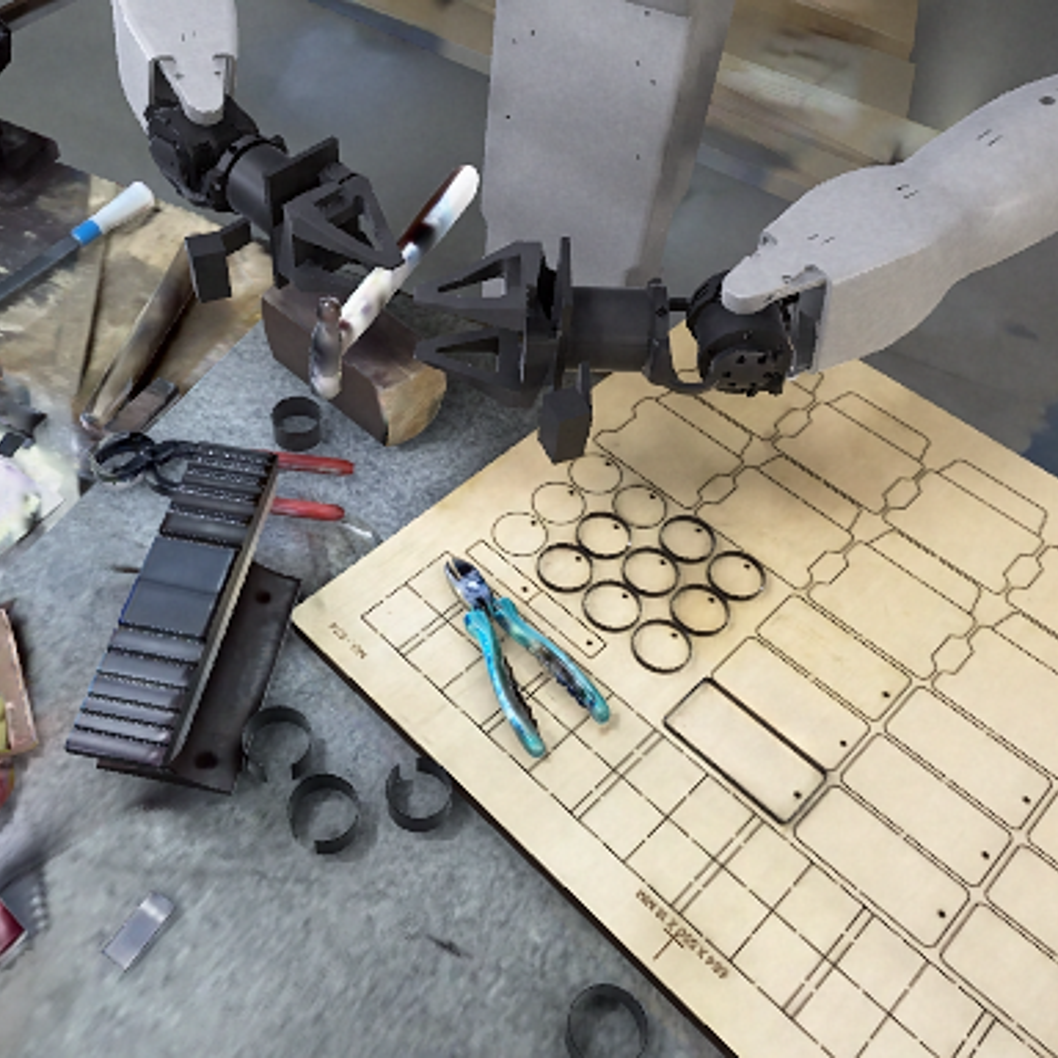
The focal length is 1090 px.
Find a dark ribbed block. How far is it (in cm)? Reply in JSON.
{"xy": [161, 687], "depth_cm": 65.8}
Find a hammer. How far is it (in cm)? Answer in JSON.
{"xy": [455, 188], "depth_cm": 81.3}
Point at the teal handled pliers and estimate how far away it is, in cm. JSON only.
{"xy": [535, 643], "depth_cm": 77.4}
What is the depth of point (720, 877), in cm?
69.1
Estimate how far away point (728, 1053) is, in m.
0.636
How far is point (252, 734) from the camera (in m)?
0.758
